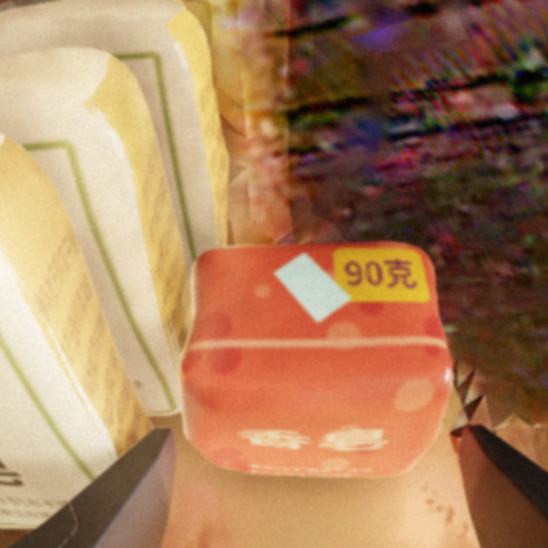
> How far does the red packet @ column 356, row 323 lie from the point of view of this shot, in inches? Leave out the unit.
4.8
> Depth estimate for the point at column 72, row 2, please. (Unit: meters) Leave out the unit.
0.119
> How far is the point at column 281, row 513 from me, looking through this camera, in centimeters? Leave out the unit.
14.7
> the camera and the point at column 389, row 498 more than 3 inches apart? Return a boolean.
true
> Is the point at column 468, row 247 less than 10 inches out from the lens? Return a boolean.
true
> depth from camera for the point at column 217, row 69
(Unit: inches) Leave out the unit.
5.5
